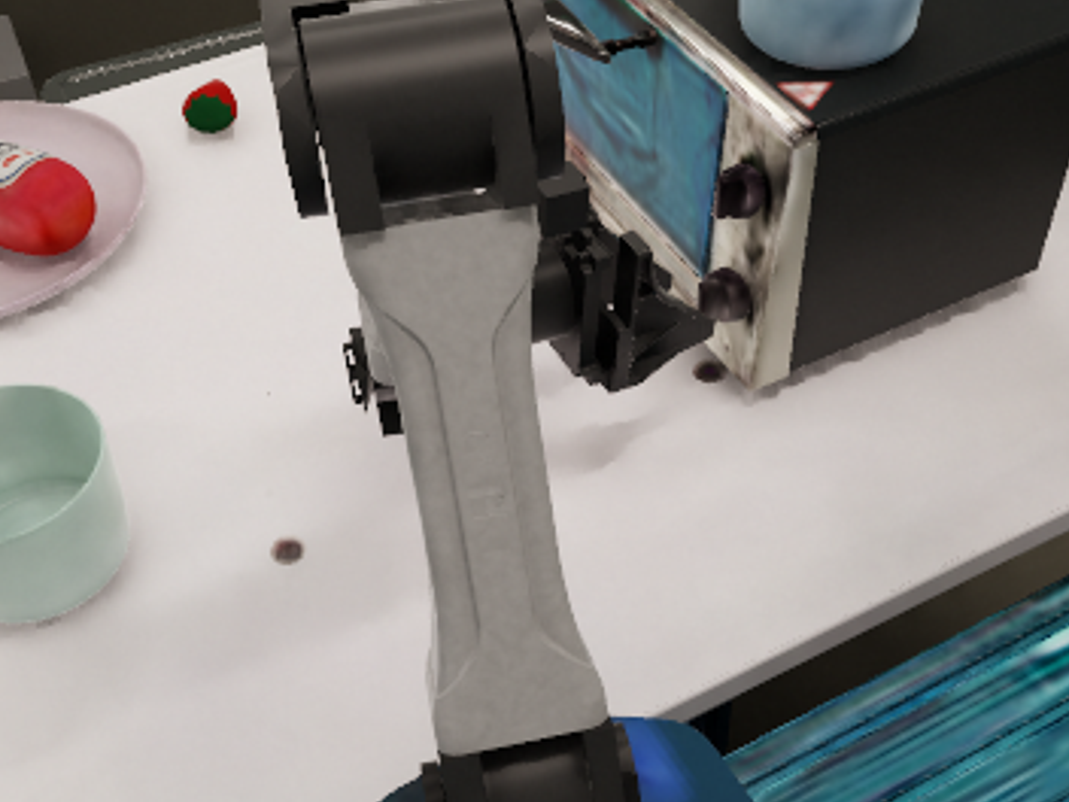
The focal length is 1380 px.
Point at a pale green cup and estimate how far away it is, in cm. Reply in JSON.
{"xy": [44, 481], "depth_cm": 87.9}
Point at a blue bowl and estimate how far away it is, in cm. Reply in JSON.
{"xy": [824, 41], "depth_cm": 78.3}
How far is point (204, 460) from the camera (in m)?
0.900
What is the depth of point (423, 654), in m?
0.793
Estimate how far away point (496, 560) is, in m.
0.488
